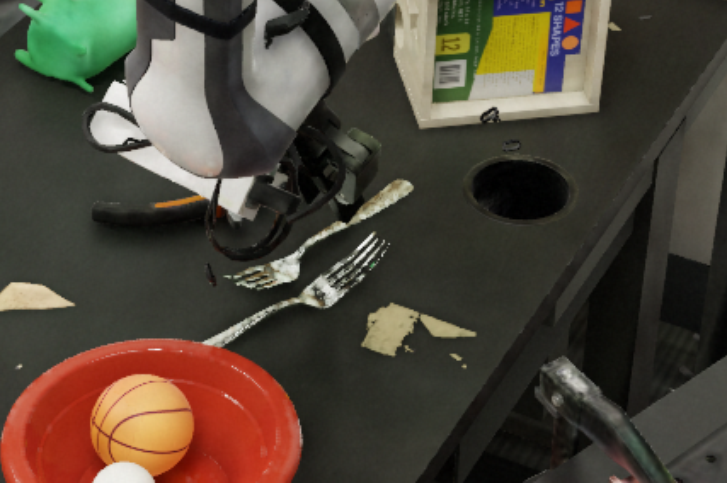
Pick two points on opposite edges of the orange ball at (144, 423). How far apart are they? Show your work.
Physical span ≈ 6.1 cm
Edges: (92, 411), (192, 434)
Span in the image = sqrt((192 - 92)^2 + (434 - 411)^2) = 103 px
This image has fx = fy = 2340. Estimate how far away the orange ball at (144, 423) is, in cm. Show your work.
Depth = focal length * physical span / span in the image = 2340 * 6.1 / 103 = 138.6 cm
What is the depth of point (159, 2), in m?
1.180
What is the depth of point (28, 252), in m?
1.595
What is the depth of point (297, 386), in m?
1.500
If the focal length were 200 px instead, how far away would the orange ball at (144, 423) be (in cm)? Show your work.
Depth = focal length * physical span / span in the image = 200 * 6.1 / 103 = 11.8 cm
